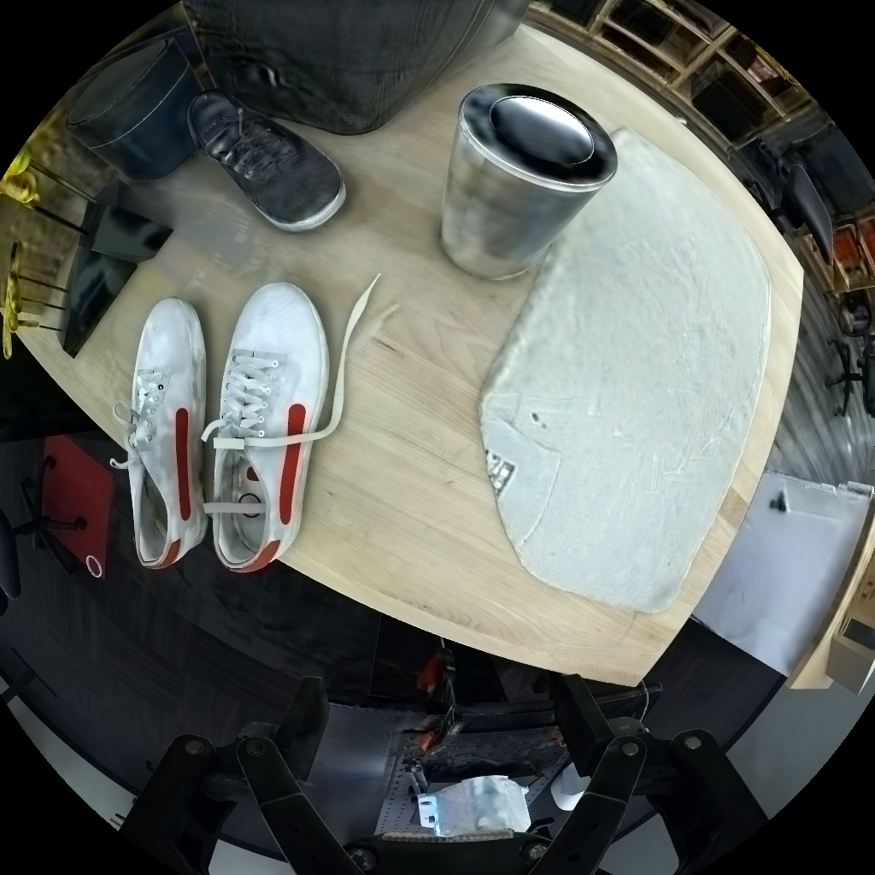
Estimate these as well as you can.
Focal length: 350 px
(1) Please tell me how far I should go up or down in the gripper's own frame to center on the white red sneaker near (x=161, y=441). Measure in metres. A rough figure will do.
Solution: 0.09 metres up
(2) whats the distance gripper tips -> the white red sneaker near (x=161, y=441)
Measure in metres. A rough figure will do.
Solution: approx. 0.26 metres
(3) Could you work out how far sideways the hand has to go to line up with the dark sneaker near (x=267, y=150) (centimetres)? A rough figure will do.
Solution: 15 centimetres to the left
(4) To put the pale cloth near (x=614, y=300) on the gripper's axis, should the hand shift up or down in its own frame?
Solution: up
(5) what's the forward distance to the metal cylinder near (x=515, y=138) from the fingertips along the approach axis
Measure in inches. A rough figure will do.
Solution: approx. 1 inch
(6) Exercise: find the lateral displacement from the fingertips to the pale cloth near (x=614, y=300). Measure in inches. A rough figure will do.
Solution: 7 inches to the right
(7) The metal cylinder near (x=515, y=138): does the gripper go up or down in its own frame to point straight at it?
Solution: up
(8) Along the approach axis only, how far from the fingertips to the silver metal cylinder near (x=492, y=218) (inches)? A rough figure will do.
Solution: approx. 3 inches
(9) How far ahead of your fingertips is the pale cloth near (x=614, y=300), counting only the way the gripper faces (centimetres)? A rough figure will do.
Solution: approx. 19 centimetres
